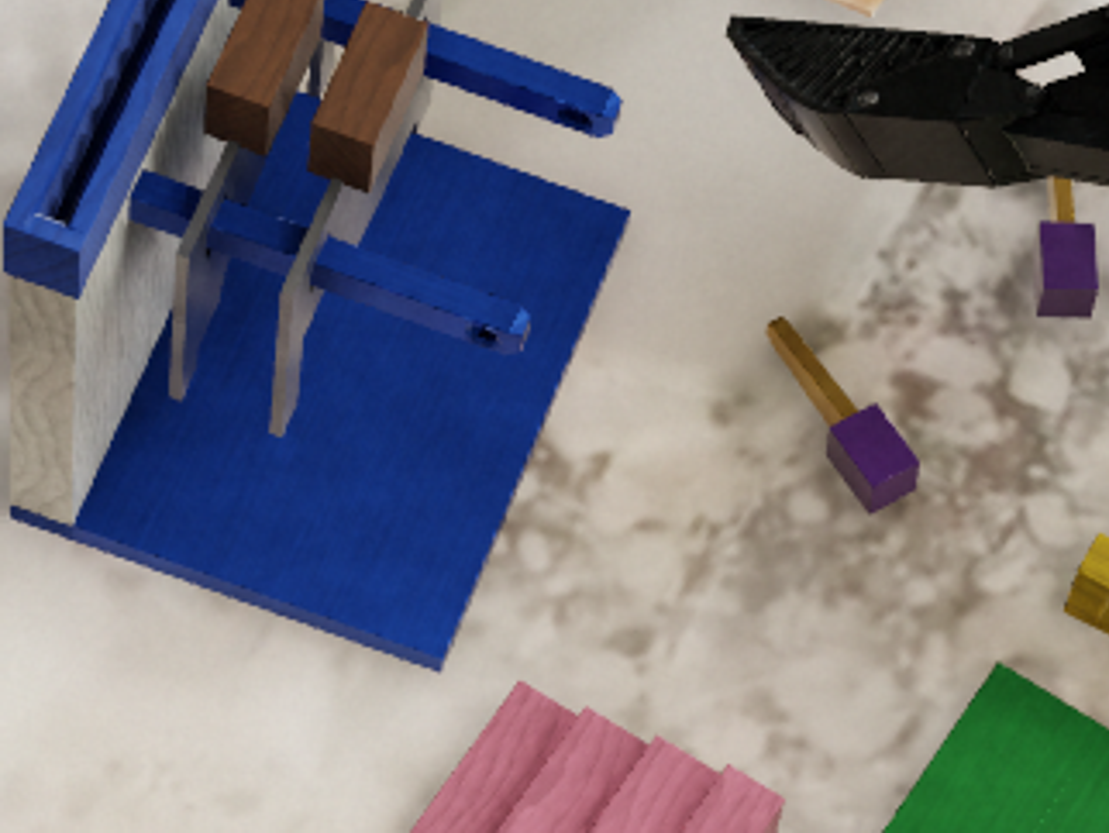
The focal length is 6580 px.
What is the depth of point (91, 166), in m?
1.451
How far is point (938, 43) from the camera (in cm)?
147.9
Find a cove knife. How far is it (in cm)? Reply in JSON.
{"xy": [380, 63], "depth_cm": 147.4}
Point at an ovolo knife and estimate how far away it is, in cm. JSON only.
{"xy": [284, 36], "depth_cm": 147.3}
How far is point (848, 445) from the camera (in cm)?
160.8
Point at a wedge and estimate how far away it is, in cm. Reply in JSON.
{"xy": [862, 445], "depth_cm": 160.8}
